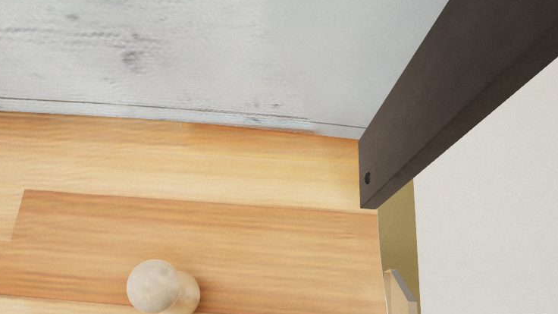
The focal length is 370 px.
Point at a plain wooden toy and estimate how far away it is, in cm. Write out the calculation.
Location: (167, 283)
Edge pixels: (151, 313), (174, 268)
Apparent size = sqrt((174 - 151)^2 + (313 - 268)^2) = 51 px
Actual size: about 1.8 cm
Depth = focal length * actual size / apparent size = 370 * 1.8 / 51 = 13.1 cm
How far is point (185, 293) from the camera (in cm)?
16.4
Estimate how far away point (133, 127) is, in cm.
22.1
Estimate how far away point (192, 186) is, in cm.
20.8
